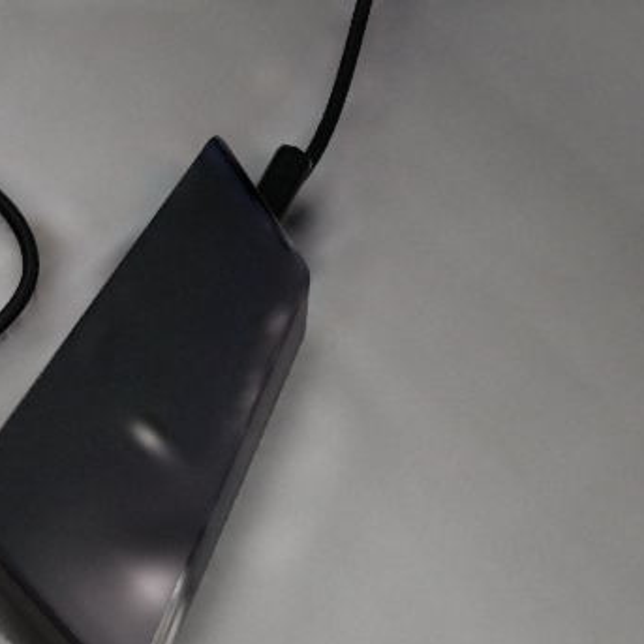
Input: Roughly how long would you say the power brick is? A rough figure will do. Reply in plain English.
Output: Approximately 12 centimetres.
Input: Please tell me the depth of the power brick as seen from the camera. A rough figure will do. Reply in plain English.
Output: The power brick sits about 59 centimetres away.
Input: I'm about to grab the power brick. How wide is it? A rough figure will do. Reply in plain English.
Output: I'd say 5 centimetres.
